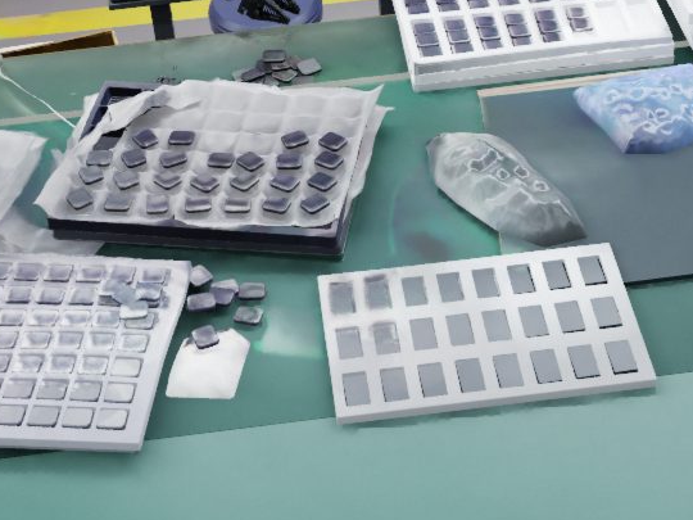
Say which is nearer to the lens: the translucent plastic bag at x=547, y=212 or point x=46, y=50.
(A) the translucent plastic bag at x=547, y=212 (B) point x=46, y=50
(A)

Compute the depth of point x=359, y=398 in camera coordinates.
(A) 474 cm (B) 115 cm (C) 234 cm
(C)

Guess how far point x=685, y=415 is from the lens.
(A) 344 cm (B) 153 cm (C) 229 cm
(C)

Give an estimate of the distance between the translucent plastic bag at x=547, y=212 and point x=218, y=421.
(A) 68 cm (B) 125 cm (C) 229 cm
(A)

